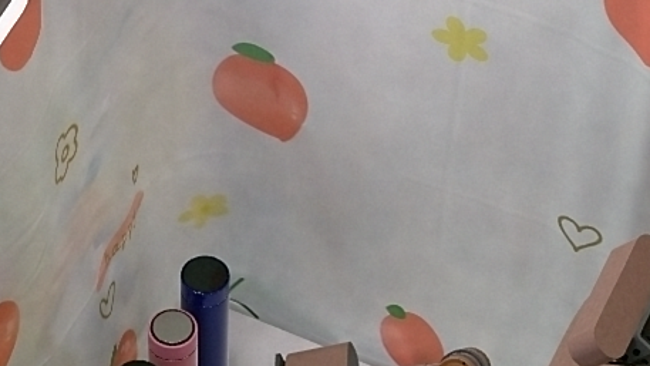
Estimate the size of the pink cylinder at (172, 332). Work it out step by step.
Physical size: about 6.7 cm
Edge pixels: (172, 309), (172, 359)
Size in the image = 359 - 309 = 50 px
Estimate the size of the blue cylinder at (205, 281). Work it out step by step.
Physical size: about 7.0 cm
Edge pixels: (205, 254), (205, 307)
Size in the image = 307 - 254 = 53 px
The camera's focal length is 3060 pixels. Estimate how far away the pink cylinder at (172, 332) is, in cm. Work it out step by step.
Distance = focal length * physical size / size in the image = 3060 * 6.7 / 50 = 410.0 cm
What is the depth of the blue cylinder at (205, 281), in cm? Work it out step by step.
Distance = focal length * physical size / size in the image = 3060 * 7.0 / 53 = 404.2 cm
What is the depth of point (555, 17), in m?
3.529
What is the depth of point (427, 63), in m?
3.675
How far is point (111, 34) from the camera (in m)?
3.583
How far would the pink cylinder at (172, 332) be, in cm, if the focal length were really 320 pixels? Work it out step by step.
Distance = focal length * physical size / size in the image = 320 * 6.7 / 50 = 42.9 cm
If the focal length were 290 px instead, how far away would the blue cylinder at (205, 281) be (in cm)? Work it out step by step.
Distance = focal length * physical size / size in the image = 290 * 7.0 / 53 = 38.3 cm
